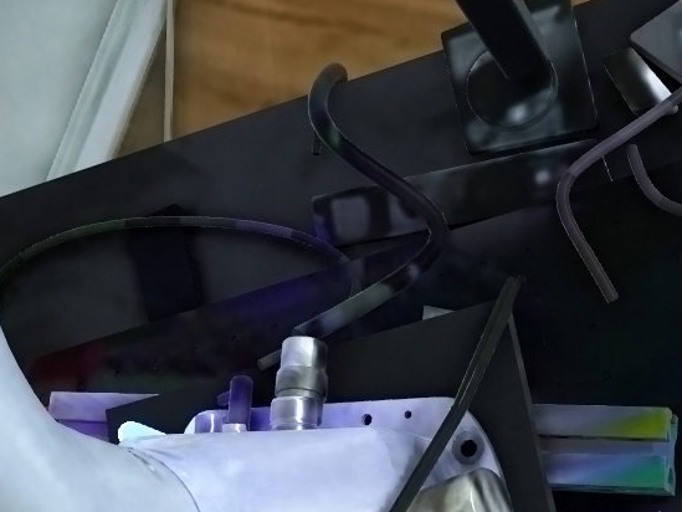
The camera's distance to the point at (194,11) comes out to 183.1 cm.
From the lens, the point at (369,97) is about 83.4 cm away.
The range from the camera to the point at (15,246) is 90.2 cm.
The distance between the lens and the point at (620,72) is 76.1 cm.
